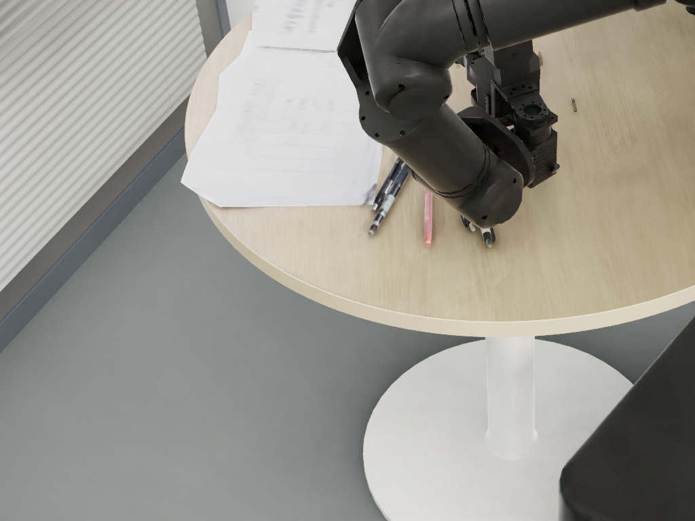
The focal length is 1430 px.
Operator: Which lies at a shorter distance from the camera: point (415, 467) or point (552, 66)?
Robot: point (552, 66)
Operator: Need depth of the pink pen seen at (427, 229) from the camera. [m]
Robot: 1.70
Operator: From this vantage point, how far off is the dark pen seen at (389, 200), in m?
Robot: 1.74
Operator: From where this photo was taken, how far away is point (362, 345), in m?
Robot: 2.62
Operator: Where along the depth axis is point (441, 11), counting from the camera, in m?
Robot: 1.31
